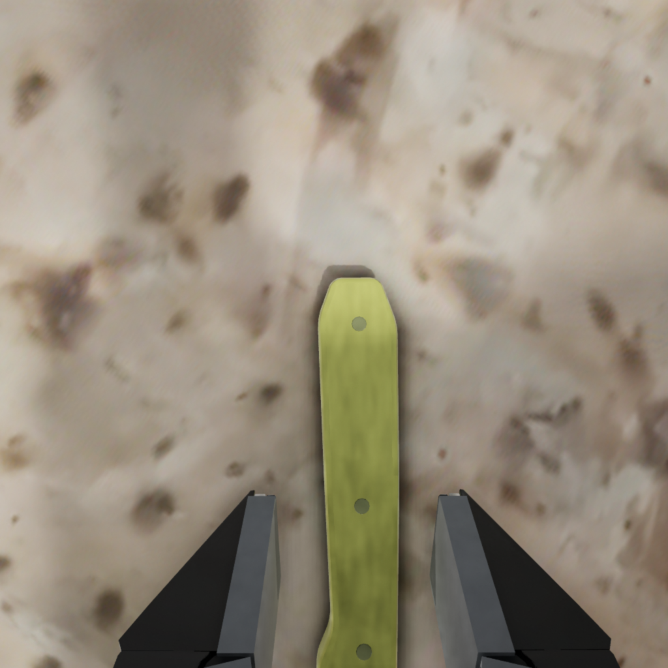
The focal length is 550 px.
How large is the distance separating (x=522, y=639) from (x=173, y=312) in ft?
0.379

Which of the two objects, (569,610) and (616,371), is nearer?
(569,610)

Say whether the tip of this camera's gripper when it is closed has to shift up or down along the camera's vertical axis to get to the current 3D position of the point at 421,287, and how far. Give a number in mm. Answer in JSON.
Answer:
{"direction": "up", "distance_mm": 61}

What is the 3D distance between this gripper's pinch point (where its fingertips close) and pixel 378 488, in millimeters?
17

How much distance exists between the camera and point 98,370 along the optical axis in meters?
0.154

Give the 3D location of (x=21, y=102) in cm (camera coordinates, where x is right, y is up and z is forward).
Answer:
(-9.3, 6.9, 16.3)

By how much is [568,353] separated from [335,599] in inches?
3.61

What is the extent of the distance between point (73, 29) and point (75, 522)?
0.475 feet

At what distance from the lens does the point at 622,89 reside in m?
0.165

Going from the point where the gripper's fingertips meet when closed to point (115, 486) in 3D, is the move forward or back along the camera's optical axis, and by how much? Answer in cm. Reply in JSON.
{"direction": "forward", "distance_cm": 2.3}

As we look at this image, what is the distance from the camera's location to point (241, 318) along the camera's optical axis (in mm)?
156

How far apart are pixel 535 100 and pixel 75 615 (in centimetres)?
19.5

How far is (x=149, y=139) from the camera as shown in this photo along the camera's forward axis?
16.2 cm

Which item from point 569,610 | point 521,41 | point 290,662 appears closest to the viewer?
point 569,610

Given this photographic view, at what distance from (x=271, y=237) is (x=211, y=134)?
3.6 cm

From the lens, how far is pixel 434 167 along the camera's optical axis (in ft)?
0.531

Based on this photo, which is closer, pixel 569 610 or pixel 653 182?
pixel 569 610

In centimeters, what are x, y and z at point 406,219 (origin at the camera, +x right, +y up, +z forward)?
(2.1, 3.3, 16.0)

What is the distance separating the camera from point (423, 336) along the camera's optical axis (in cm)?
15.6

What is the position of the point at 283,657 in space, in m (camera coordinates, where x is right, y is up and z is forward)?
(-0.013, -0.086, 0.145)

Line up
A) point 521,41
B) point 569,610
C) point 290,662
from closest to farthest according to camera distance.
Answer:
point 569,610 → point 290,662 → point 521,41

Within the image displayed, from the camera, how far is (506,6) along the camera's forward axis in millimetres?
168

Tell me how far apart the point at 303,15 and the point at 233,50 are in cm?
2.4

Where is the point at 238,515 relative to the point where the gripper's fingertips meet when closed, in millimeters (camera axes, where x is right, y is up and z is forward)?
(-25, 9, -11)

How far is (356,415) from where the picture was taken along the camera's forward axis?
0.469 feet

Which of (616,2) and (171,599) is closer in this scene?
(171,599)

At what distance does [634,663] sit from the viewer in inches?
5.73
